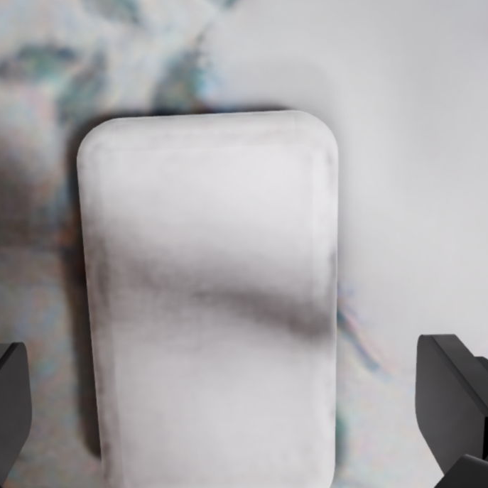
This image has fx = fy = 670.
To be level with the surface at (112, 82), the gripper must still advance 4.0 centimetres.
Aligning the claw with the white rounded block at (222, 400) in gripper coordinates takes 0.1 centimetres right and 1.9 centimetres down.
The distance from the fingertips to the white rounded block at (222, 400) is 2.8 centimetres.
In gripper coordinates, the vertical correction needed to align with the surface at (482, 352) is 1.4 centimetres down.
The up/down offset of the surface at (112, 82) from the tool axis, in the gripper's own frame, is 6.3 centimetres up.
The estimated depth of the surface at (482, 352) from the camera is 19.4 centimetres.
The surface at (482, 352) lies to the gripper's right.
